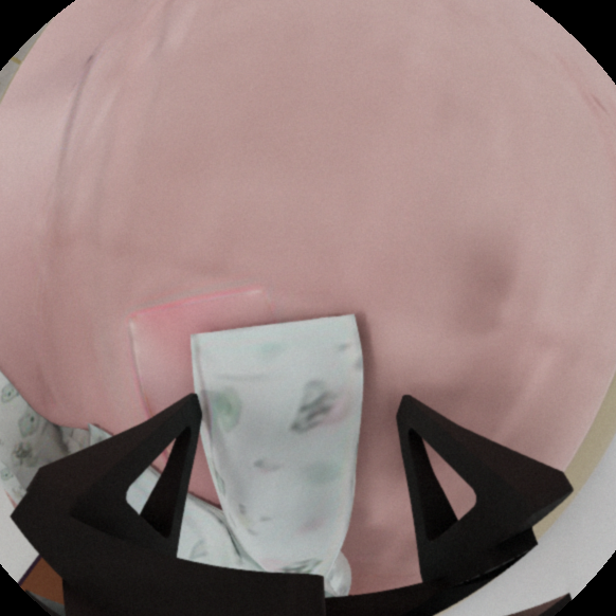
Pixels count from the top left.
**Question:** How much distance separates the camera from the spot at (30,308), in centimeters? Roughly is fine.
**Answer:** 11 centimeters

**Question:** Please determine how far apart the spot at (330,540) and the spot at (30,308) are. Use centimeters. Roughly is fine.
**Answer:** 23 centimeters

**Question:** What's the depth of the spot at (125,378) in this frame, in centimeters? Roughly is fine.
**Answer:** 12 centimeters

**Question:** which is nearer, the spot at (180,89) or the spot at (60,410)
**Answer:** the spot at (180,89)

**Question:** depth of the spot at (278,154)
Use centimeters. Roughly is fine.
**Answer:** 10 centimeters

